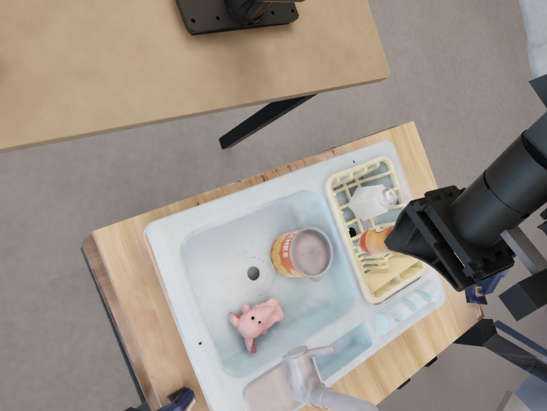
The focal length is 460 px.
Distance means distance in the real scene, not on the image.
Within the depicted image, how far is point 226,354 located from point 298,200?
222mm

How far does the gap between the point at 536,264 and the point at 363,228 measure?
1.074 feet

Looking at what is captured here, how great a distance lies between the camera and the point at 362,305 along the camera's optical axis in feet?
2.01

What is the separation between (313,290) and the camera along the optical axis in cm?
64.4

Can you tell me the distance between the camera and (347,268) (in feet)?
2.01

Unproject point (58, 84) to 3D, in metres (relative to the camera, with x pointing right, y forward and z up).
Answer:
(-0.261, 0.578, 0.147)

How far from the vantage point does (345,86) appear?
819 mm

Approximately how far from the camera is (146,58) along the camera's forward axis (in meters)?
0.64

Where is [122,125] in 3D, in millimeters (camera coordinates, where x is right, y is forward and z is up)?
(-194, 608, 103)

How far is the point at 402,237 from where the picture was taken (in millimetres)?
504

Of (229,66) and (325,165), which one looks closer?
(325,165)

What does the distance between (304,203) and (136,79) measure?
0.914 ft

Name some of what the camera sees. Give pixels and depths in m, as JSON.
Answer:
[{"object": "pink stuffed toy", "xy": [251, 317], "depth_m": 0.564}, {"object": "yellow dish rack", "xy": [385, 281], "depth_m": 0.634}, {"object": "white shaker", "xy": [369, 198], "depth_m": 0.652}, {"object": "grey faucet handle", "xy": [303, 348], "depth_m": 0.508}]

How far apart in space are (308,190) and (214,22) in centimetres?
28.7

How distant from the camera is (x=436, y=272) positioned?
0.69m

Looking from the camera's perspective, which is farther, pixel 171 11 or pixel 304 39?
pixel 304 39

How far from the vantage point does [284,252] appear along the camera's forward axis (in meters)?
0.58

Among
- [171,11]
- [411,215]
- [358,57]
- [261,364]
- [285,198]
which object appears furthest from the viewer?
[358,57]
